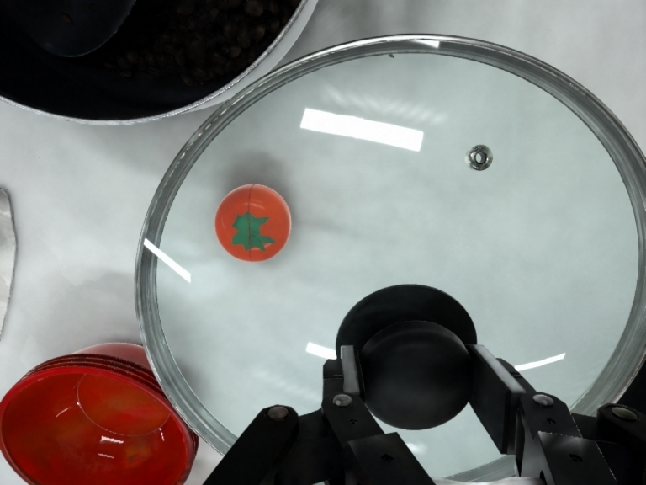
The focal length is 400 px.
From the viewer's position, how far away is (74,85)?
0.883 feet

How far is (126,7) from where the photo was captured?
0.849ft

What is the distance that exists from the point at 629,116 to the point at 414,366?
29.6 centimetres

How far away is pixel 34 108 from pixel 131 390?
0.270m

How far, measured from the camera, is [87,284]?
0.359m

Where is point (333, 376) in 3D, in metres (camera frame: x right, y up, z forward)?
(0.004, -0.047, 0.140)

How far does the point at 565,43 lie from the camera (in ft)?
0.949

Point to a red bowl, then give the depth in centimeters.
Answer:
(128,368), 31.6 centimeters

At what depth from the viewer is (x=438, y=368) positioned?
14.3 centimetres

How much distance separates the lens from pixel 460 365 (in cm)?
14.4

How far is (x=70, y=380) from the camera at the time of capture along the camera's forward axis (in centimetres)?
36.6

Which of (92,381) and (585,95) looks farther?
(92,381)

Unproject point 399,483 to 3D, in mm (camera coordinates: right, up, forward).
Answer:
(15, -48, 80)

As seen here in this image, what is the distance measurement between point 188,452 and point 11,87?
288mm

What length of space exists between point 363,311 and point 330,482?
67 millimetres

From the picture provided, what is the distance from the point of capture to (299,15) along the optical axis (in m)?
0.191

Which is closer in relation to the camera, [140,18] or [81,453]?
[140,18]
